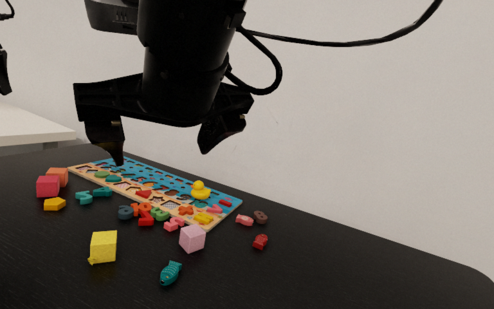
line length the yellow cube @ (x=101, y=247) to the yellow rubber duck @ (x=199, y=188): 268 mm
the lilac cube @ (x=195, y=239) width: 54 mm
